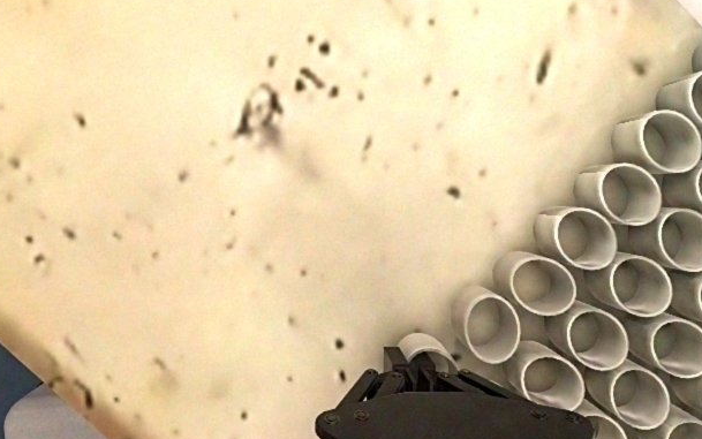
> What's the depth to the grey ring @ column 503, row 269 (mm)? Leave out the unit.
200
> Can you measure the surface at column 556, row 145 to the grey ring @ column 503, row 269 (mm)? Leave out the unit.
73
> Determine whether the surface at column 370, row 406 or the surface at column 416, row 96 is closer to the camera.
surface at column 370, row 406
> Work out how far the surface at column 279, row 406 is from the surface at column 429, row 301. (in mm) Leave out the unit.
98
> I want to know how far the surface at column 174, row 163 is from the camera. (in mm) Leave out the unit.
185
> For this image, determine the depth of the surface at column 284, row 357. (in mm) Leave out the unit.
199
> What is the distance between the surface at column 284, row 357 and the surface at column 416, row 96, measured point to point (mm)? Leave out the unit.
155
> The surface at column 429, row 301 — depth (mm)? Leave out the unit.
206
